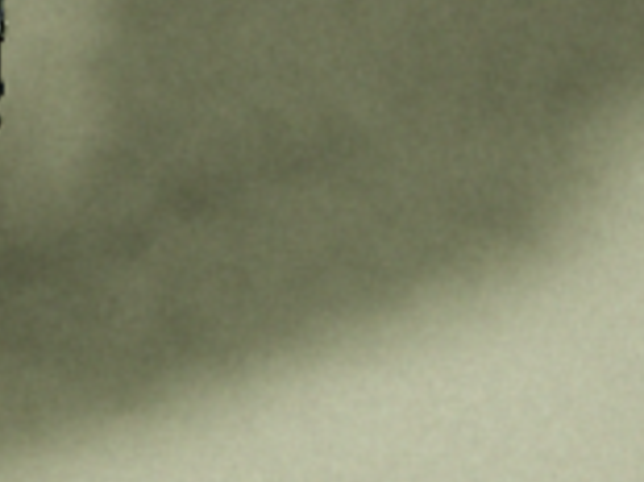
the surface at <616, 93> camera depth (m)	1.40
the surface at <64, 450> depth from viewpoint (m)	1.30
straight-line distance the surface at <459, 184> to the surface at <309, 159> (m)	0.03
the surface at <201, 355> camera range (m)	1.33
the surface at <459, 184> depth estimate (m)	1.37
